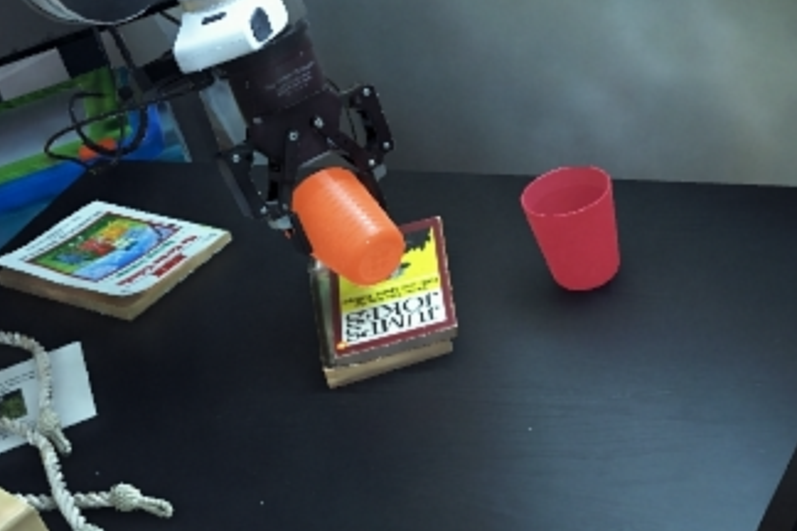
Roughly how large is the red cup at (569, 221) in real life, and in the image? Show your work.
Actual size ≈ 10.4 cm
Edge pixels: (563, 167), (577, 289)
Apparent size = √((577 - 563)² + (289 - 167)²) = 123 px
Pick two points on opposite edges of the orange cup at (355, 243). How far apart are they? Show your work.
Actual size ≈ 10.3 cm
Edge pixels: (305, 180), (384, 279)
Apparent size = √((384 - 305)² + (279 - 180)²) = 127 px
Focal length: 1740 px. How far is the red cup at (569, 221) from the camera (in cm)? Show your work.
Distance from the camera = focal length · actual size / apparent size = 1740 · 10.4 / 123 = 147.1 cm
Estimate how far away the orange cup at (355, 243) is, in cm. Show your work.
Distance from the camera = focal length · actual size / apparent size = 1740 · 10.3 / 127 = 141.1 cm
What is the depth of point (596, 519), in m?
1.238
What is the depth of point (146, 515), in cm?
134.9
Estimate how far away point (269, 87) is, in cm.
135.8
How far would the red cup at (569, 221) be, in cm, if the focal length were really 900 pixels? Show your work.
Distance from the camera = focal length · actual size / apparent size = 900 · 10.4 / 123 = 76.1 cm
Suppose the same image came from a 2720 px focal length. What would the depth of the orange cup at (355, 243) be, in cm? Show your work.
Distance from the camera = focal length · actual size / apparent size = 2720 · 10.3 / 127 = 220.6 cm
